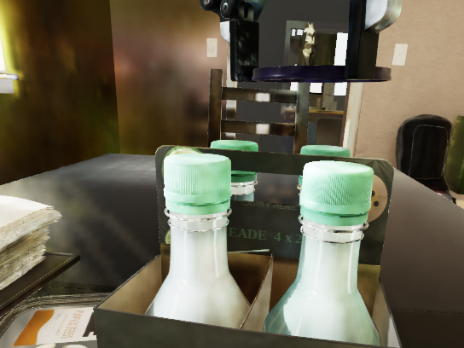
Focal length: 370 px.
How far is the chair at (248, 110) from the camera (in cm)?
149.9
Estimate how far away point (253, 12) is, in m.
0.25
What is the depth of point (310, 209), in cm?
13.2
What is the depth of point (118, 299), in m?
0.15
